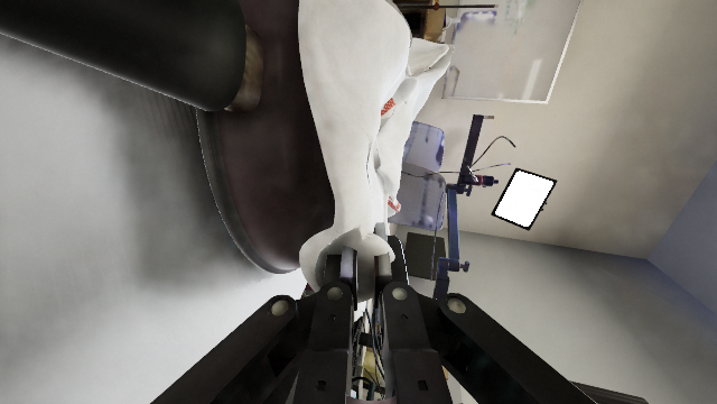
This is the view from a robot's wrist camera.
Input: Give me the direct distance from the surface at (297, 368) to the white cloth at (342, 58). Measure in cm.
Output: around 33.1 centimeters
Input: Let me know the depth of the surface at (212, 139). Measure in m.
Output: around 0.119 meters
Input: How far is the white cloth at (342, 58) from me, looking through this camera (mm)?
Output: around 88 millimeters
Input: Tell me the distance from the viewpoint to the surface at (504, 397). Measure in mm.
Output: around 68 millimeters
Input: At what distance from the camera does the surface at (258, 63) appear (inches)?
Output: around 4.4 inches
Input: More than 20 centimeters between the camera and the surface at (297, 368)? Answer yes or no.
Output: yes
